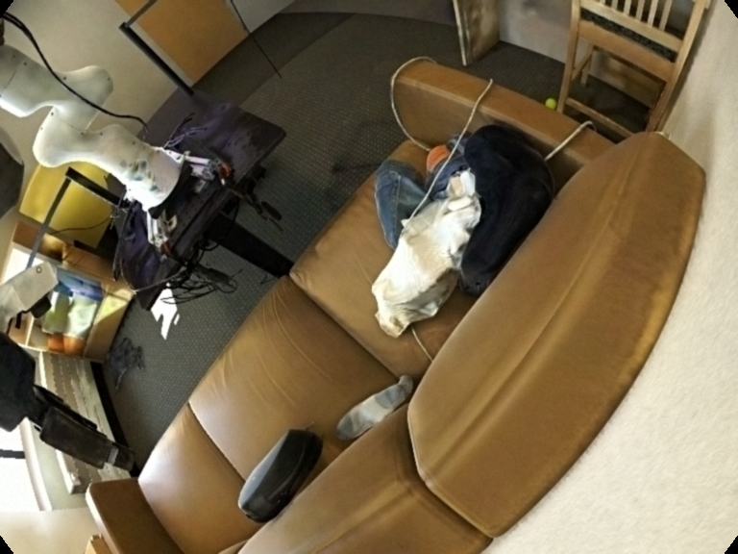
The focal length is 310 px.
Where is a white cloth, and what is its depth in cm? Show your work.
Location: (423, 277)
Opposite edges: (402, 236), (459, 268)
Span in the image = √((459 - 402)² + (268 - 236)²) = 65 px
Physical span ≈ 14.8 cm
Distance = focal length × physical span / span in the image = 310 × 14.8 / 65 = 70.6 cm
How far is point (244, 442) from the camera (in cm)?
77.2
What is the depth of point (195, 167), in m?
0.680
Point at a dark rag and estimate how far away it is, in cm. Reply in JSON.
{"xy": [135, 362], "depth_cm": 164.7}
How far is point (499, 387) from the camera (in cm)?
28.8
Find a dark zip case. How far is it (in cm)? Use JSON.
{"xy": [276, 471], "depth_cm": 53.4}
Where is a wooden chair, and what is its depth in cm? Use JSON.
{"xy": [624, 55], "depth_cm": 65.8}
